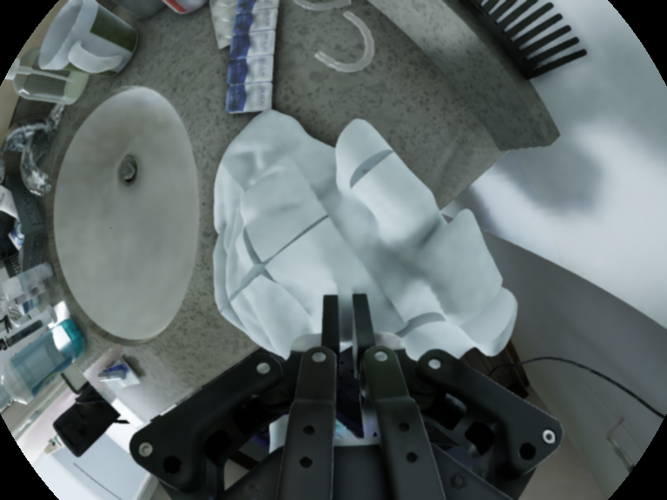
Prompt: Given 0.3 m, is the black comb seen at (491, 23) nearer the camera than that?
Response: Yep.

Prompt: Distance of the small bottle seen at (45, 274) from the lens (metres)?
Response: 0.258 m.

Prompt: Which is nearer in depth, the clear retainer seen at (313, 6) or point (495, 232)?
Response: The clear retainer seen at (313, 6).

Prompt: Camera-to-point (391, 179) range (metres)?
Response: 0.105 m.

